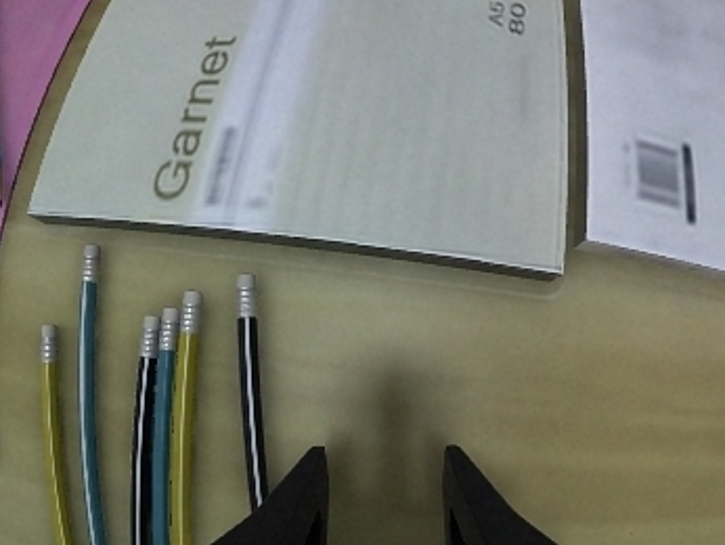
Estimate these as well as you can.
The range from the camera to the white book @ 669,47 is 172 mm.
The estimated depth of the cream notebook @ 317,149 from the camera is 161 mm.
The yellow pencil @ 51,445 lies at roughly 148 mm from the camera.
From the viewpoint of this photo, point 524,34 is 171 mm away.
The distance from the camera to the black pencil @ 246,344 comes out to 154 mm.
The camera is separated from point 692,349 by 155 mm.
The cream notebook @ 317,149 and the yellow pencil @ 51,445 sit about 150 mm from each other.
